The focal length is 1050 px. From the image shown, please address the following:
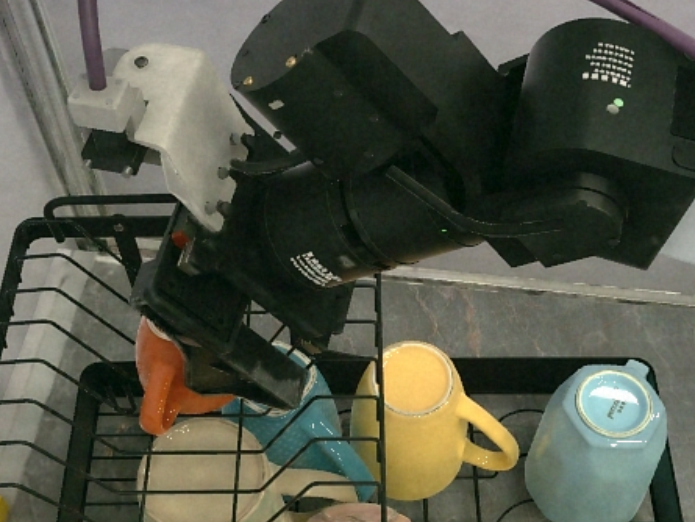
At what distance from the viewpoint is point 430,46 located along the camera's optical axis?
0.379 meters

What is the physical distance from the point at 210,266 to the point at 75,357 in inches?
16.48

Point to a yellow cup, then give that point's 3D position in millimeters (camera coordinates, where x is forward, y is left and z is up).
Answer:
[424, 413], at (649, -48, -95)

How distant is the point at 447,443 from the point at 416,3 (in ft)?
1.198

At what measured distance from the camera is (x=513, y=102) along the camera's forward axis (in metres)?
0.413

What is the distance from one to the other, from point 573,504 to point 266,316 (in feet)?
0.961

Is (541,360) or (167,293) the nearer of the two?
(167,293)

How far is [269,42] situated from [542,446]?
1.253 ft

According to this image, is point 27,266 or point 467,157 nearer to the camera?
point 467,157

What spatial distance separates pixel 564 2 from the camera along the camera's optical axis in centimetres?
66.9

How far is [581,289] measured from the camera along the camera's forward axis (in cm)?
88.7

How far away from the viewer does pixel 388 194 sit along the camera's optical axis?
1.361 ft

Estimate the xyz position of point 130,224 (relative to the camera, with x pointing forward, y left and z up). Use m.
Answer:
(0.596, 0.123, 0.021)

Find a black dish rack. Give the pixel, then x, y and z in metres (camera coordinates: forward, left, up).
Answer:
(125, 383), at (0.761, 0.160, -0.089)

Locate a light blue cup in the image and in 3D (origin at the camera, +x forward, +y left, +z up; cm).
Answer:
[578,447], at (63.9, -14.2, -11.4)

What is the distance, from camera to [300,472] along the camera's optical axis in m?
0.640

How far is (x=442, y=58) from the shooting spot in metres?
0.382

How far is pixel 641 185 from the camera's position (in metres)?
0.355

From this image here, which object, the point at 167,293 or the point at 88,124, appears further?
the point at 167,293

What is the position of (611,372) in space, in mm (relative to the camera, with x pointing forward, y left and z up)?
(653, -166, -70)
